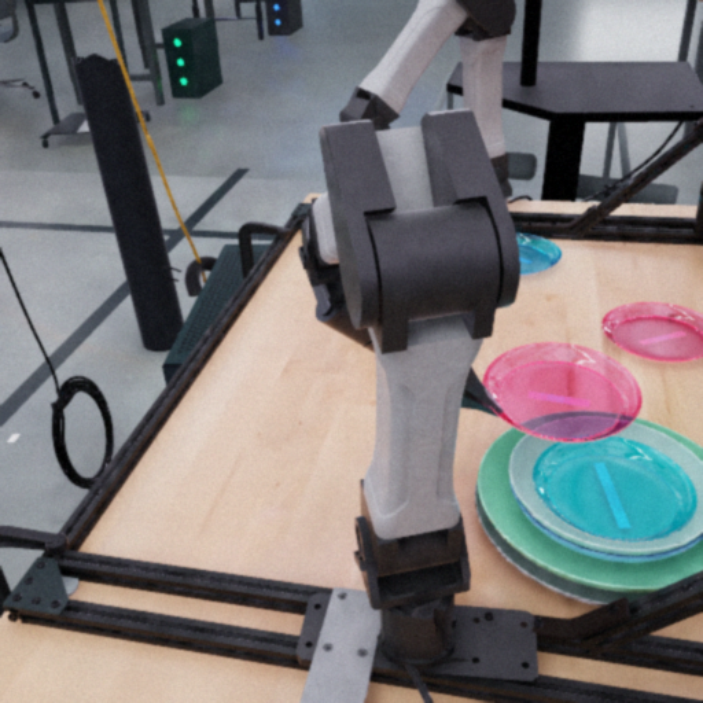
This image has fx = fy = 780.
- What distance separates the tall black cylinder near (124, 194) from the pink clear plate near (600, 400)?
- about 1.939 m
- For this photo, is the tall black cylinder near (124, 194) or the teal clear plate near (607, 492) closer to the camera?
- the teal clear plate
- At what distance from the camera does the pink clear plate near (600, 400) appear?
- about 0.792 m
